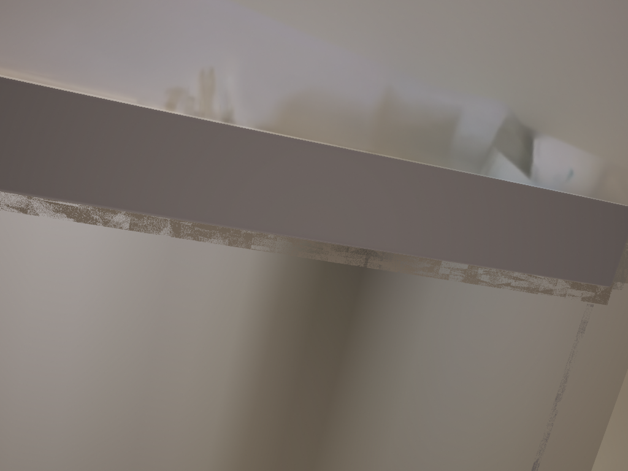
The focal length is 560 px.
Is the camera more than 200 centimeters away from the spot at pixel 585,324?
no
Is the camera more than 200 centimeters away from the spot at pixel 571,355?
no
Is the camera more than 40 centimeters away from the spot at pixel 565,376?
yes
Is the camera more than 40 centimeters away from the spot at pixel 537,460?
yes
Is the camera more than 38 centimeters away from the spot at pixel 581,332?
yes
Is the camera more than 40 centimeters away from the spot at pixel 593,306?
yes
